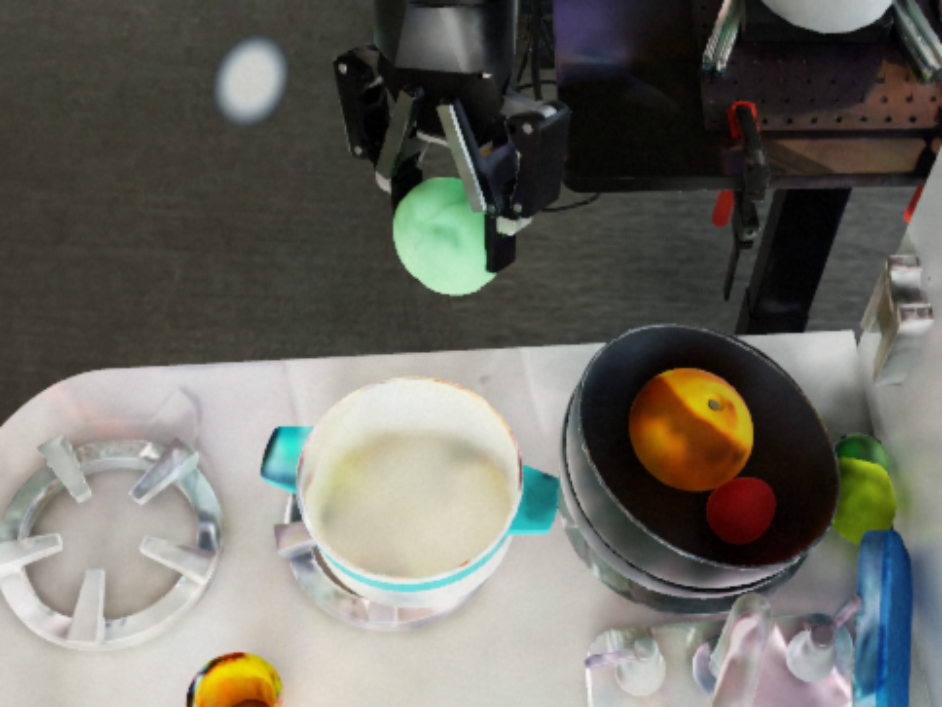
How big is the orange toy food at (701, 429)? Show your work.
Physical size ≈ 7.5 cm
Opposite edges: (629, 429), (753, 429)
Apparent size = 753 − 629 = 124 px
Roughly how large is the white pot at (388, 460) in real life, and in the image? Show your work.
Physical size ≈ 13.2 cm
Opposite edges: (346, 395), (485, 578)
Apparent size = √((485 − 346)² + (578 − 395)²) = 230 px
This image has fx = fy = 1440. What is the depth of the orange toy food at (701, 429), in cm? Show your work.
Distance from the camera = focal length × physical size / apparent size = 1440 × 7.5 / 124 = 87.1 cm
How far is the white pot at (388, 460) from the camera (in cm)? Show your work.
Distance from the camera = focal length × physical size / apparent size = 1440 × 13.2 / 230 = 82.6 cm
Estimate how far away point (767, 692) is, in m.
0.826
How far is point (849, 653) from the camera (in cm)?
83.9
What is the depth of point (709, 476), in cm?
85.5
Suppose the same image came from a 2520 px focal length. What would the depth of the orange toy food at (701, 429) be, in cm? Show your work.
Distance from the camera = focal length × physical size / apparent size = 2520 × 7.5 / 124 = 152.4 cm
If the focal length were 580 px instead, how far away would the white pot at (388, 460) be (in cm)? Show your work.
Distance from the camera = focal length × physical size / apparent size = 580 × 13.2 / 230 = 33.3 cm
